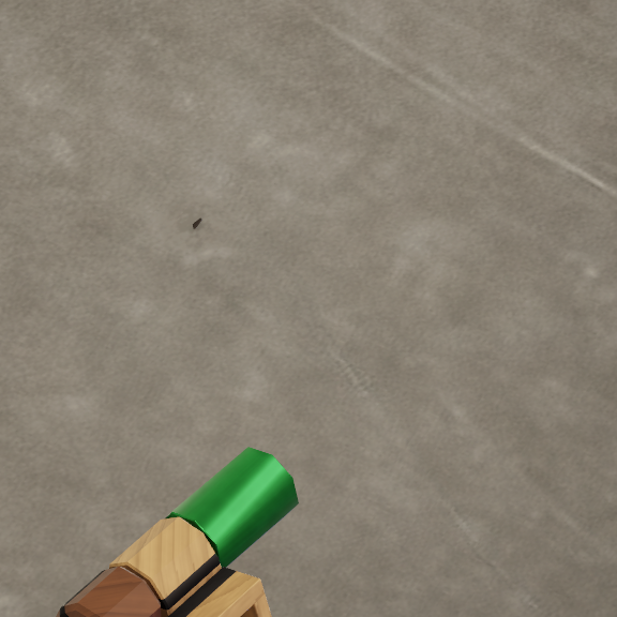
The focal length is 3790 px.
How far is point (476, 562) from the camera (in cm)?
97.6
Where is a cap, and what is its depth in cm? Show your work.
Location: (253, 487)
Opposite edges: (211, 478), (261, 536)
Span in pixels = sqrt((261 - 211)^2 + (536 - 478)^2) = 77 px
Physical span: about 1.5 cm
Depth = focal length * physical span / span in pixels = 3790 * 1.5 / 77 = 73.8 cm
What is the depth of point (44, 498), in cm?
98.7
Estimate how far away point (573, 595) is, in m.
0.97
